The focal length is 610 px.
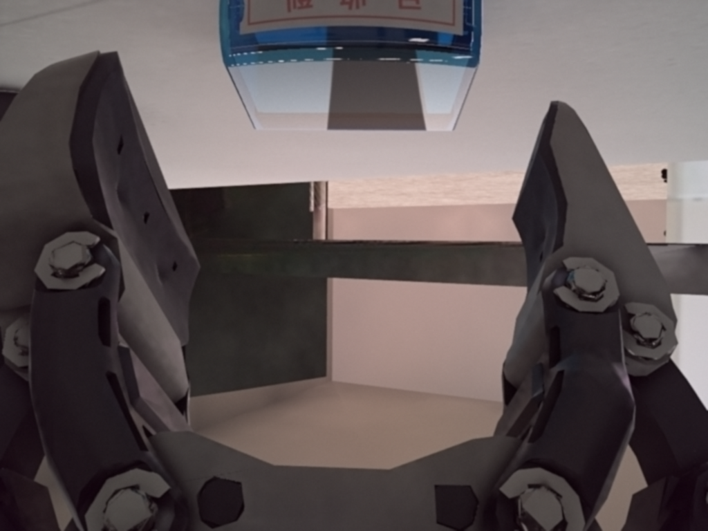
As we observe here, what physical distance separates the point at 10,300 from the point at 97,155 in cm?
2.5

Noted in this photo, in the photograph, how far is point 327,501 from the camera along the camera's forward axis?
0.223 feet

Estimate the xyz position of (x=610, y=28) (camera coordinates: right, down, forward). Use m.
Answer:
(0.058, -0.054, 0.138)

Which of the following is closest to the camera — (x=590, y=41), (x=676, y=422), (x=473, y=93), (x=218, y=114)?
(x=676, y=422)

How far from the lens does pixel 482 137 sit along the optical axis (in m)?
0.271

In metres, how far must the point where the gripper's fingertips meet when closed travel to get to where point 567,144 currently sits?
0.045

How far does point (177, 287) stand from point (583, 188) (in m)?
0.082

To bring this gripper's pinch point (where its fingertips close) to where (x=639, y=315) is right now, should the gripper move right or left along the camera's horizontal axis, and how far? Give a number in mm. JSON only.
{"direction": "right", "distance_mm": 42}

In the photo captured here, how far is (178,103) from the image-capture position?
0.213 metres

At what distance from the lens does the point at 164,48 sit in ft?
0.507

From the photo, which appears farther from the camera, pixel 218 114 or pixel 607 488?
pixel 218 114

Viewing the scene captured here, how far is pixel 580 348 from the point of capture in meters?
0.076

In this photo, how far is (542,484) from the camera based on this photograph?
6.4 cm

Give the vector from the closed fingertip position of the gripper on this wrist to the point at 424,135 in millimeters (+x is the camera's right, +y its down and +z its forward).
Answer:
(32, -23, 144)

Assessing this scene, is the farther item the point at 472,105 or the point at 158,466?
the point at 472,105

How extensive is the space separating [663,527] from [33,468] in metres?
0.088

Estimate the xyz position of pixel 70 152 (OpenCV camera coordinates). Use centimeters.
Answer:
(-3.8, -1.5, 8.1)

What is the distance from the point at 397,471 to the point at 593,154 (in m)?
0.066

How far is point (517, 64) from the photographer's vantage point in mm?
165

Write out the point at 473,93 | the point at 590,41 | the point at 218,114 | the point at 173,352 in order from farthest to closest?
the point at 218,114, the point at 473,93, the point at 590,41, the point at 173,352

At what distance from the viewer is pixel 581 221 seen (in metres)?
0.097

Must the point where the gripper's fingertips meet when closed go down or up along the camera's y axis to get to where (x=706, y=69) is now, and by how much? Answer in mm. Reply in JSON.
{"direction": "up", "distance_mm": 20}

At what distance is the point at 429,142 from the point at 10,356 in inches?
8.93

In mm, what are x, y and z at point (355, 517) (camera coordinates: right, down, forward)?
(0, 28, 67)

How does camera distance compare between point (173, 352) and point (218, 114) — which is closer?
point (173, 352)

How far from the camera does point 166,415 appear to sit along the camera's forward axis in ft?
0.290

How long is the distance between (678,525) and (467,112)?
172 mm
